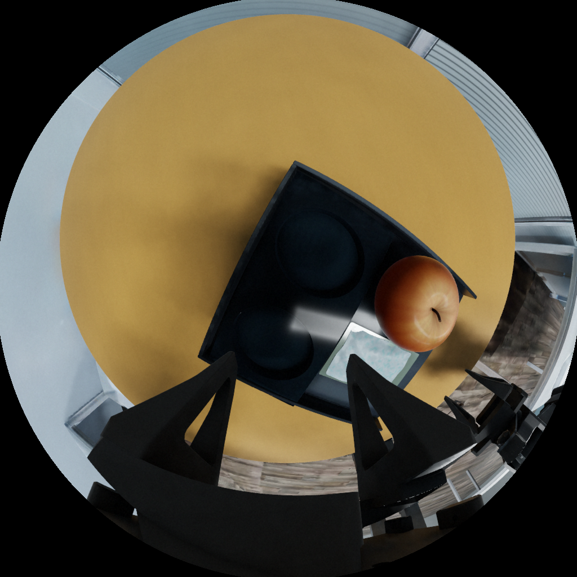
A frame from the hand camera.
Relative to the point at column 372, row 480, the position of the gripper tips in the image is higher.
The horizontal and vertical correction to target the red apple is 101 mm to the right and 14 mm up.
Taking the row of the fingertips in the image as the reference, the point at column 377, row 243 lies above it.
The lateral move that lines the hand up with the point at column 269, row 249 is 21 mm to the left.
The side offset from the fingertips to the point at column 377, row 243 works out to 72 mm to the right.
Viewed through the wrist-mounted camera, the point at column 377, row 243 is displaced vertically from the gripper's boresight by 50 mm up.
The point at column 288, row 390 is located 100 mm from the end effector's fingertips.
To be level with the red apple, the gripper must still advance 27 mm.
